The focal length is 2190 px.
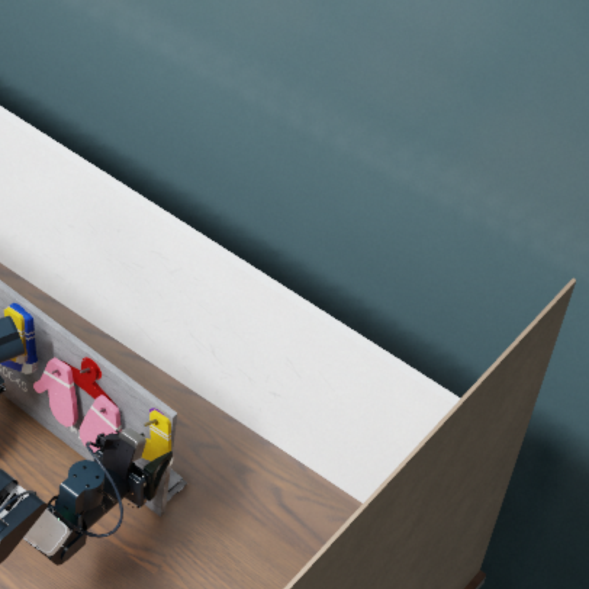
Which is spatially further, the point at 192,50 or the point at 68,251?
the point at 68,251

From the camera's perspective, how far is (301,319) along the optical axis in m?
3.62

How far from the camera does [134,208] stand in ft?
12.21

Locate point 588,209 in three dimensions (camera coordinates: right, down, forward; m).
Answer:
(0.452, -0.131, 3.367)

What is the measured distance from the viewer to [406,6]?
130.92 inches

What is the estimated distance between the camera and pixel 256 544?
375.1cm

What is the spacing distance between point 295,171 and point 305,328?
0.28 metres

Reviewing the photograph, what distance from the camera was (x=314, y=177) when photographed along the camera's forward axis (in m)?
3.70

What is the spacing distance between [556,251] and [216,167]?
67.9cm

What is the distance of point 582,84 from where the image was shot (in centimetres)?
321.7

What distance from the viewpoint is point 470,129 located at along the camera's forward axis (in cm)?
340.9

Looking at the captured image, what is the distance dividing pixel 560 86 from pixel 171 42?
29.97 inches

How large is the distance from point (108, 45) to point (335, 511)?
0.90 meters

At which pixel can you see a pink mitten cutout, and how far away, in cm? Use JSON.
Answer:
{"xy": [68, 415], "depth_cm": 372.4}

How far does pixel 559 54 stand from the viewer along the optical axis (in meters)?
3.21

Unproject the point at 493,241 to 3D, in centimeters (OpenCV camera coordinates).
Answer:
(32.3, -8.6, 353.5)

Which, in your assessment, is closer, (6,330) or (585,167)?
(585,167)

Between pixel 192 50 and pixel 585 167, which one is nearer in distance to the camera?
pixel 585 167
